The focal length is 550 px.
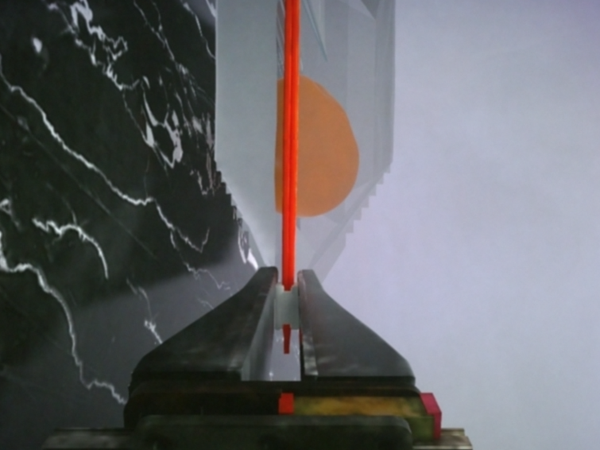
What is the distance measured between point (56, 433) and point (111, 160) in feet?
0.37

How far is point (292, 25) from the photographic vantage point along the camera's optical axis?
0.18 meters

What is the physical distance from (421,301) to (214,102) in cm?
31.7

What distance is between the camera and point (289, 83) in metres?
0.18

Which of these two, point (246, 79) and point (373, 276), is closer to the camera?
point (246, 79)

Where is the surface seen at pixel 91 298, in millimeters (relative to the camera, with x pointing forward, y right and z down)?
(175, -66, 23)

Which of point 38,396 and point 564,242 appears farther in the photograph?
point 564,242

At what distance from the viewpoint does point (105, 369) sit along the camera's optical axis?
178 mm

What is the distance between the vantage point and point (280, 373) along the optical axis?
0.42 metres

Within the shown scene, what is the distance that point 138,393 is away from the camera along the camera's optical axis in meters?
0.11

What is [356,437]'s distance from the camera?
0.319ft

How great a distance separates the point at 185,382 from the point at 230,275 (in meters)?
0.21

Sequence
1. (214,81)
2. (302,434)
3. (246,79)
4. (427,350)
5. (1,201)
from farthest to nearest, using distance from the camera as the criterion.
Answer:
(427,350)
(214,81)
(246,79)
(1,201)
(302,434)

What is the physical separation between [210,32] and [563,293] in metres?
0.40

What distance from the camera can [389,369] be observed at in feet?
0.38

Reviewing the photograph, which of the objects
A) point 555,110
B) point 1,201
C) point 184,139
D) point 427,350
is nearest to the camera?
point 1,201

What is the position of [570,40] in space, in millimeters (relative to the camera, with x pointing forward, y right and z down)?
(655, 325, -222)

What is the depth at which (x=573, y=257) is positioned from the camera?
1.764ft

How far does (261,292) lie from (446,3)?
2.204 ft

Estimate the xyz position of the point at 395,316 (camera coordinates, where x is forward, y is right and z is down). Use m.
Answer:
(0.547, 0.095, 0.092)

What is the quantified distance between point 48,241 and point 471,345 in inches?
17.57

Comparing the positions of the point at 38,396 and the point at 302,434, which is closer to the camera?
the point at 302,434

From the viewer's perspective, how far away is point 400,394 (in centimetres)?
11.0
